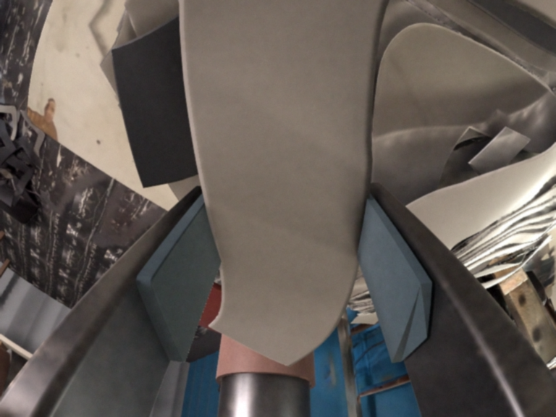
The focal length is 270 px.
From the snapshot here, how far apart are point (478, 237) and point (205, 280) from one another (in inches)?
5.96

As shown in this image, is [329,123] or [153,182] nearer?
[329,123]

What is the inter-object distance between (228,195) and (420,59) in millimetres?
91

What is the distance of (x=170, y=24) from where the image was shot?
0.086m

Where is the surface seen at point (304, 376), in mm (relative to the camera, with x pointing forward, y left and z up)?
(378, -42, -265)

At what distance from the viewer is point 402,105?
0.103 m

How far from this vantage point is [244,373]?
0.368 meters

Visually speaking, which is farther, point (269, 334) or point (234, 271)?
point (269, 334)

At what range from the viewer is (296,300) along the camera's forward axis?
0.308 ft

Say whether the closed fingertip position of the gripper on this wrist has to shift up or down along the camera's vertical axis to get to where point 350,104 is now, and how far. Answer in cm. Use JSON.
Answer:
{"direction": "up", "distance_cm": 2.6}

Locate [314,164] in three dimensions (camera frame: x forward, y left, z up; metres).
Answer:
(0.061, -0.008, 0.010)

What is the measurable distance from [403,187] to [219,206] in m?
0.100

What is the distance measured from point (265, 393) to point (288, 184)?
0.394 meters

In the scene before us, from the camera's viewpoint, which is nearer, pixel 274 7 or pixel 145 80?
pixel 274 7

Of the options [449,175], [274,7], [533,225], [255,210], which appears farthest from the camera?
[533,225]

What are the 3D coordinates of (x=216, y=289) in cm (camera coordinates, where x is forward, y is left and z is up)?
(84.9, 19.8, -26.4)

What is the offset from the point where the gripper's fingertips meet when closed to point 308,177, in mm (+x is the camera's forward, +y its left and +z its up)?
(-18, -4, 11)

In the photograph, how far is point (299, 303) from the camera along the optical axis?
9.5cm

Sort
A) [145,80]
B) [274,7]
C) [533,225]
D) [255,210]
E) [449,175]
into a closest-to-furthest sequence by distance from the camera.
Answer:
[274,7], [255,210], [145,80], [449,175], [533,225]

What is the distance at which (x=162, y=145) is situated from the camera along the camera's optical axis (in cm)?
11.8

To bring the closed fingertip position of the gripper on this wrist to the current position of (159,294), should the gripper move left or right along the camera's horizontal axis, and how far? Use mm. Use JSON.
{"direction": "left", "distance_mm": 22}

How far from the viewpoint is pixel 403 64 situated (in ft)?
0.295

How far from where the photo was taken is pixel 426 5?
8.2 cm

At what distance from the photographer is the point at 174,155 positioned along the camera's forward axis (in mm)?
121

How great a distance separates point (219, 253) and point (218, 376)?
0.420 metres

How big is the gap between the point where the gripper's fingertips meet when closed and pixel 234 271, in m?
0.023

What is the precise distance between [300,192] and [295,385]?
411 mm
